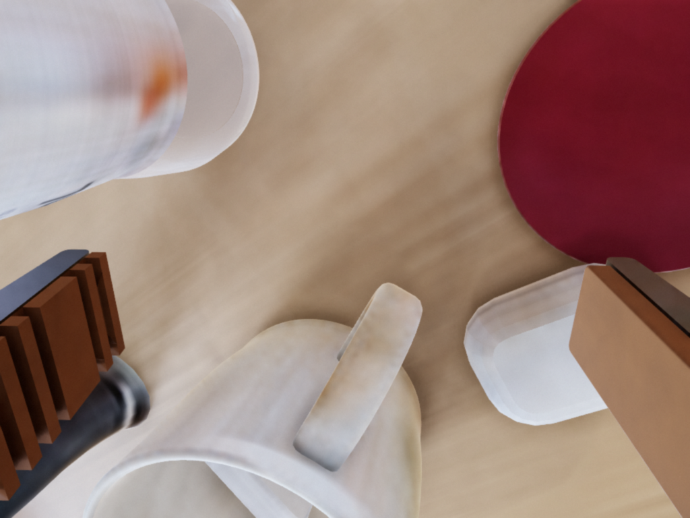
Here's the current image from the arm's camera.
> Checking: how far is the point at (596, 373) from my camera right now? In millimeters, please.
67 millimeters
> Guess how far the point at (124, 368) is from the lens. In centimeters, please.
21.8 centimeters
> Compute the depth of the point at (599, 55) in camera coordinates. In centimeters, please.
13.6 centimeters
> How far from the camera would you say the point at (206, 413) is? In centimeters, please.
12.7 centimeters
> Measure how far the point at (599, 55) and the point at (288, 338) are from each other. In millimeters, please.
123 millimeters
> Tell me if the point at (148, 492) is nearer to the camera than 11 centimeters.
no
